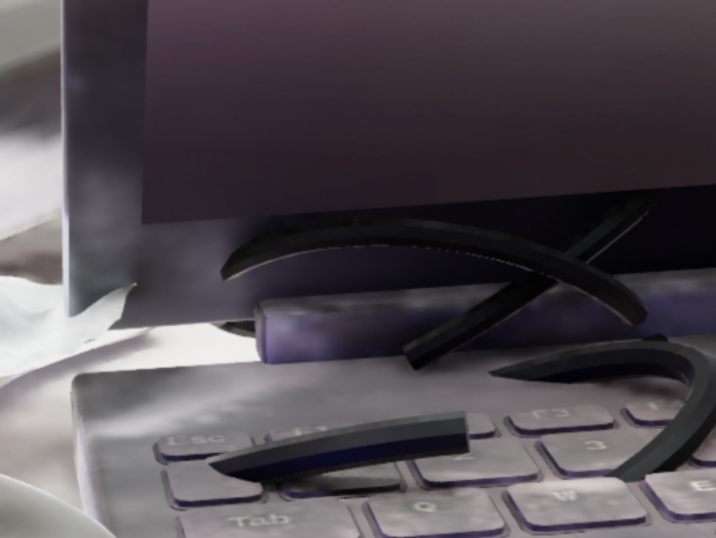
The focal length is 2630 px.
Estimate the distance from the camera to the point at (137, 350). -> About 46.9 cm.
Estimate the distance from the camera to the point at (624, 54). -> About 38.1 cm.
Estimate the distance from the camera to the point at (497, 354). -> About 41.2 cm.
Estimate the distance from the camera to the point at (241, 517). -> About 34.3 cm.
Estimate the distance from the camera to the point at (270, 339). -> About 40.9 cm.
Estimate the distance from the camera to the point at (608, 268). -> About 42.4 cm.
